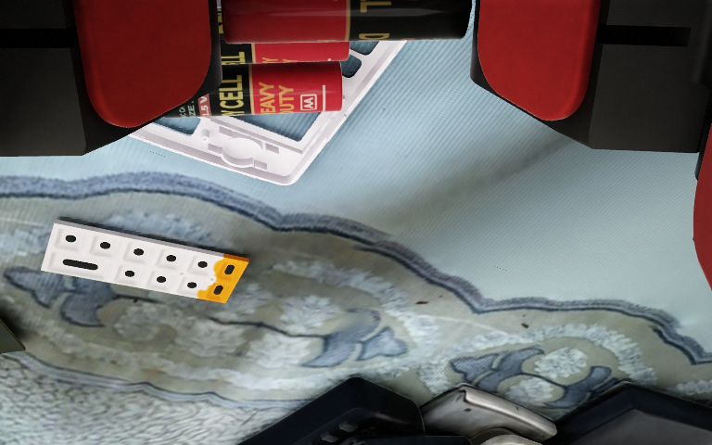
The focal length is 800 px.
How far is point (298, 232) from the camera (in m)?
0.28
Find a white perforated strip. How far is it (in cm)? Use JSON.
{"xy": [64, 242], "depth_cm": 26.2}
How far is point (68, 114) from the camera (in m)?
0.12
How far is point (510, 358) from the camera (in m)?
0.35
